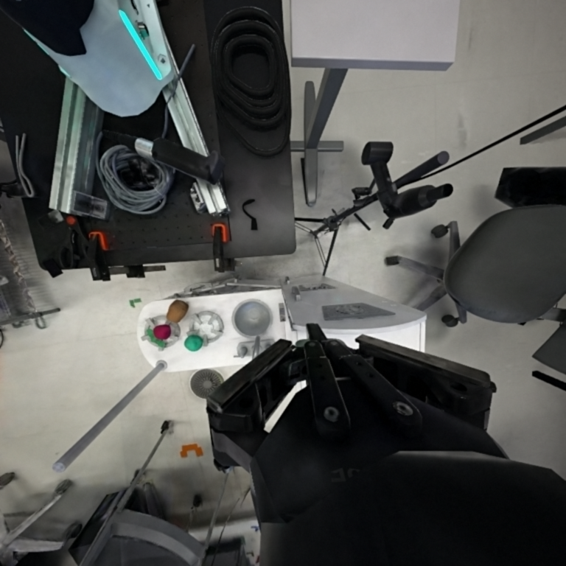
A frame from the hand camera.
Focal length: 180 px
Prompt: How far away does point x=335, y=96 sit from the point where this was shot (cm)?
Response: 68.2 cm

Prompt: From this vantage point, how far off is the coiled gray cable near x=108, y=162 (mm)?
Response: 357 mm

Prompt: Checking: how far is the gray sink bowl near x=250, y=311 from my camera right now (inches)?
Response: 30.4 in

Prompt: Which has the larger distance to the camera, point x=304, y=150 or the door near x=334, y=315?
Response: Point x=304, y=150

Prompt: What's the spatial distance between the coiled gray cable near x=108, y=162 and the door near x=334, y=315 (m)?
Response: 0.545 m

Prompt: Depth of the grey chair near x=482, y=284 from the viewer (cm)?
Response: 70.1 cm

